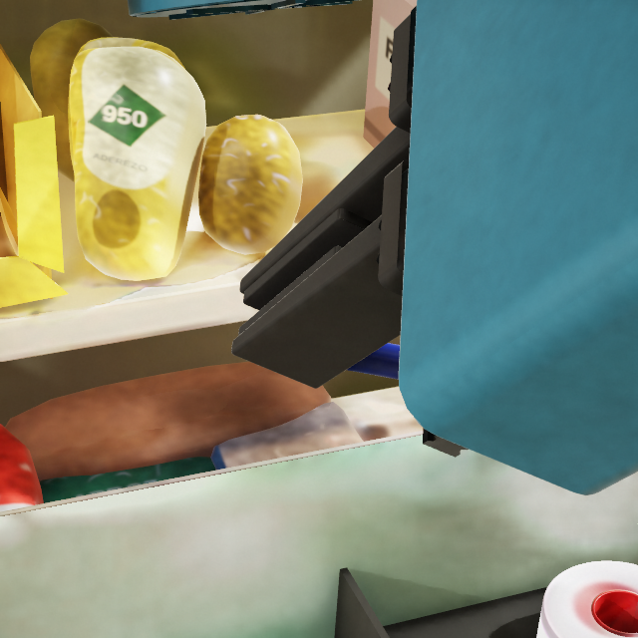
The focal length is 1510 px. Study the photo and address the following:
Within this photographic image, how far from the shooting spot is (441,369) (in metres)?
0.242

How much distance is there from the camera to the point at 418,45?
29.3 cm

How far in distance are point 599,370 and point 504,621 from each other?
1.284 ft

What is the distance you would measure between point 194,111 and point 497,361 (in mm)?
924

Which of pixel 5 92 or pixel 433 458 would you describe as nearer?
pixel 433 458

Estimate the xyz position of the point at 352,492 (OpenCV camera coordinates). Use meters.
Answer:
(0.012, 0.064, 0.555)

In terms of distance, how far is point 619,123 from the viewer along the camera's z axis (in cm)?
22.2

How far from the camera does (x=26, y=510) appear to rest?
0.503m

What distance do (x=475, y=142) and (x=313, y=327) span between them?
8.4 centimetres

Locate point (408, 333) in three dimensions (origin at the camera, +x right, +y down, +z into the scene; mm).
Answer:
(15, 2, 253)

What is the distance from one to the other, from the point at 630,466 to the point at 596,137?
0.195ft

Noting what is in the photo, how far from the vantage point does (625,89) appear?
224 millimetres

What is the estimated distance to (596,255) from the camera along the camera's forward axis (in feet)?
0.708

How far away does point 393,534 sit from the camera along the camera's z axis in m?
0.574

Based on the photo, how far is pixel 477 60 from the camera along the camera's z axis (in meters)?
0.269

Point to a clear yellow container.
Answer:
[158, 136]

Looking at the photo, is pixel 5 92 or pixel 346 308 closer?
pixel 346 308

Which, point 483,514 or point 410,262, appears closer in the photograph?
point 410,262
